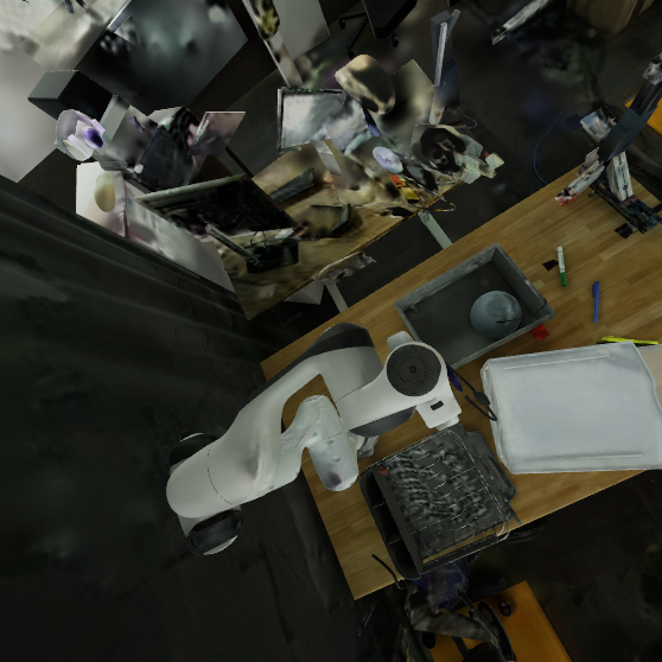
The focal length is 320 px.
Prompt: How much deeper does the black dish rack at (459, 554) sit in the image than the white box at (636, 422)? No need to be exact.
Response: about 24cm

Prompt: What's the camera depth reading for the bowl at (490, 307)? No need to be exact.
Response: about 99cm

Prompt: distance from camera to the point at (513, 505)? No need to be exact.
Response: about 95cm

